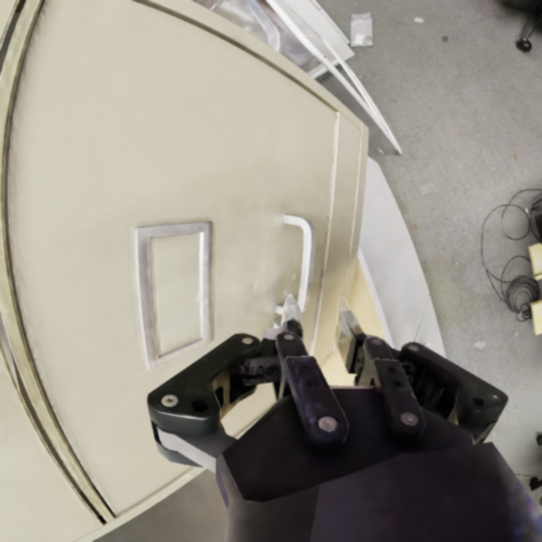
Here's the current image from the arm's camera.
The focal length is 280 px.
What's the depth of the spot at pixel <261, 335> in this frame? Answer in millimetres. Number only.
257
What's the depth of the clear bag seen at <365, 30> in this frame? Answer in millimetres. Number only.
1036
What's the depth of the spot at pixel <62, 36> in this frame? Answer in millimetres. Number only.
67
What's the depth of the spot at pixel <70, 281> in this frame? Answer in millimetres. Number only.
109
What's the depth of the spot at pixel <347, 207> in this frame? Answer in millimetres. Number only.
359
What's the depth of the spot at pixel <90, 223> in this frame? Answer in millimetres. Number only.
112
